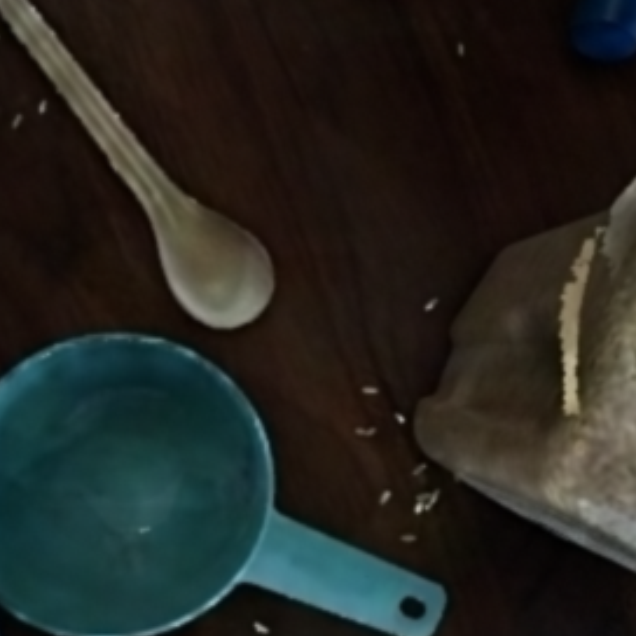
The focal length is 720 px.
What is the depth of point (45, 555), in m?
0.24
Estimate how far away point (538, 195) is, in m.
0.31
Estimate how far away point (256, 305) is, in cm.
27.8
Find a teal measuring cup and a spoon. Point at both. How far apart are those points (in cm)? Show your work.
Teal measuring cup: at (90, 510), depth ≈ 25.9 cm
Spoon: at (232, 286), depth ≈ 27.6 cm
Difference across the image ≈ 9.4 cm
Depth difference = 27.6 - 25.9 = 1.7 cm
Total distance = sqrt(difference across the image^2 + depth difference^2) = sqrt(9.4^2 + 1.7^2) = 9.6 cm
